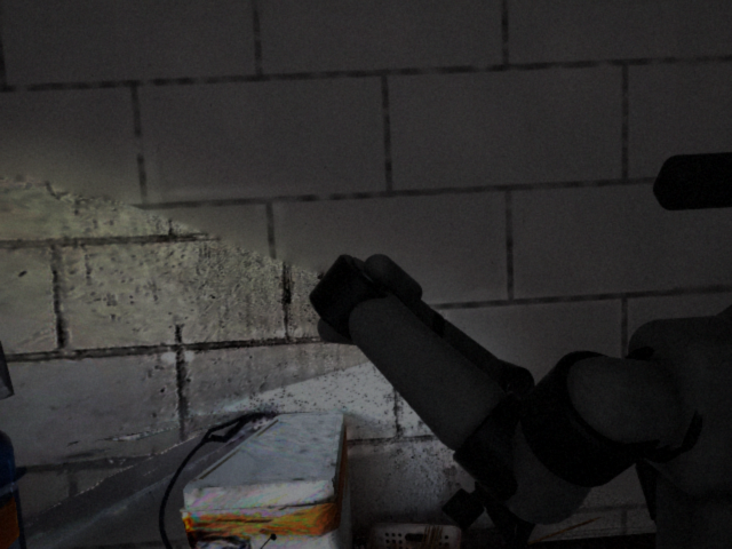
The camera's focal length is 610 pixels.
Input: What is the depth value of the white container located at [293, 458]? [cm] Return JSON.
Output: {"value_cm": 89.5}
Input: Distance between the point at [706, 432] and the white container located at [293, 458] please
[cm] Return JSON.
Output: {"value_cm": 57.9}
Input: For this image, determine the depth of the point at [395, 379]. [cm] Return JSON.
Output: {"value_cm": 61.1}
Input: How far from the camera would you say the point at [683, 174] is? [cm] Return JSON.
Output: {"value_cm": 47.9}
